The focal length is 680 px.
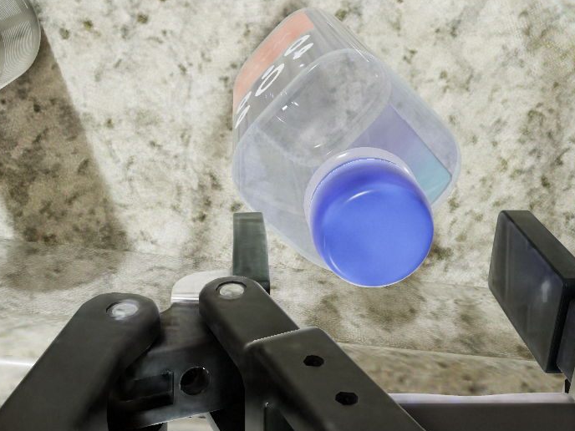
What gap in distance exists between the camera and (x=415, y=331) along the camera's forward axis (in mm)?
328

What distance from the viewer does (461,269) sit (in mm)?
378

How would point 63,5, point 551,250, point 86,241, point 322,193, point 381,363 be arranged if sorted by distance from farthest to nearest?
point 86,241 > point 63,5 > point 381,363 > point 322,193 > point 551,250

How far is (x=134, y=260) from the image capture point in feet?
1.156

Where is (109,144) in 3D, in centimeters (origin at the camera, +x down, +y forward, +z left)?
(-3.6, 33.8, 8.9)

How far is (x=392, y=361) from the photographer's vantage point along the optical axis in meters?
0.279

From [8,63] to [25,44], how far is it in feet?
0.075

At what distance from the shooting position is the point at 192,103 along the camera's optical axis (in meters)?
0.333

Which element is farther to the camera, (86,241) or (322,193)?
(86,241)

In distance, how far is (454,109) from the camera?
34.3 cm

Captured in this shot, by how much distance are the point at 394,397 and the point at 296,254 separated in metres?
0.269

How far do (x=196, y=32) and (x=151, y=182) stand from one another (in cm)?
7.9

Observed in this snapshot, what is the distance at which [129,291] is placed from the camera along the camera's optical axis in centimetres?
32.2

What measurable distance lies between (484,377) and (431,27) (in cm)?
16.1

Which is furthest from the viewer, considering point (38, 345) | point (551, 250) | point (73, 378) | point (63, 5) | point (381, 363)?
point (63, 5)

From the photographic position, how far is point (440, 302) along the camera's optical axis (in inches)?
14.12

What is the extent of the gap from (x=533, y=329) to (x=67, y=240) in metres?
0.269

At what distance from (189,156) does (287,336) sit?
0.829ft

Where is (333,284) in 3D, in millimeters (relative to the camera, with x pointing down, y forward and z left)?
(36, 360, -24)

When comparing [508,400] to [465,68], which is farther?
[465,68]

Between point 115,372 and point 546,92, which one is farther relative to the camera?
point 546,92

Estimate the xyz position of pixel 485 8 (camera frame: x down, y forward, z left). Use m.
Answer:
(-0.095, 0.325, -0.091)

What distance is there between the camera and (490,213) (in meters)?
0.366
